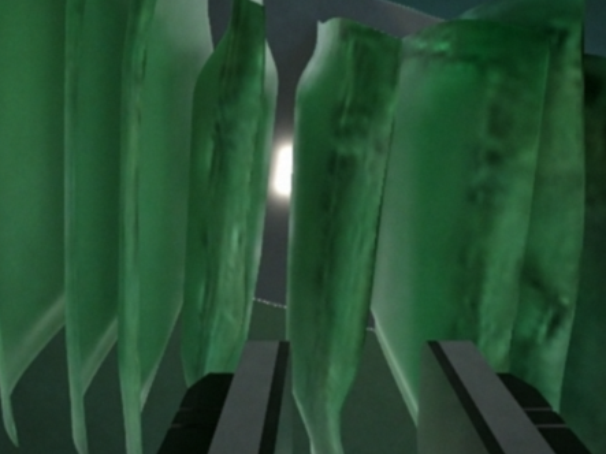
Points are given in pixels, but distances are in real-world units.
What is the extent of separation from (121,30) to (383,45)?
1.76 inches

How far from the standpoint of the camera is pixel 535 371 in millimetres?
99

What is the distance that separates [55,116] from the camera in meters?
0.101

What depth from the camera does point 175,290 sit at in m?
0.127

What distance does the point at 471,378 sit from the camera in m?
0.077

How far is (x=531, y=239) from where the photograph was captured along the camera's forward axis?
0.092 meters

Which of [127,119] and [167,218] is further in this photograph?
[167,218]

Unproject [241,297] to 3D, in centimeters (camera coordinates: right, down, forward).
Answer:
(-0.9, 1.0, 8.9)

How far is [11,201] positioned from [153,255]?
0.078 feet

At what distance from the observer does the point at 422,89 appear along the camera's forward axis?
10.5 cm

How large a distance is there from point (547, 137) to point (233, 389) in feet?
0.176

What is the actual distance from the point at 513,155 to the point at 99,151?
63mm

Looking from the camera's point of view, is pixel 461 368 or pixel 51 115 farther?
pixel 51 115

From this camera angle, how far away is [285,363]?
0.267 ft

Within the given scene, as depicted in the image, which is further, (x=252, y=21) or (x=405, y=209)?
(x=405, y=209)

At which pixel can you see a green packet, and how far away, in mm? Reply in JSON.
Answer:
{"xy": [338, 190], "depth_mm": 90}

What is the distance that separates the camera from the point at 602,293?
0.090 meters

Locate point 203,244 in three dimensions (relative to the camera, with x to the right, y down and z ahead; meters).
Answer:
(-0.016, 0.003, 0.098)
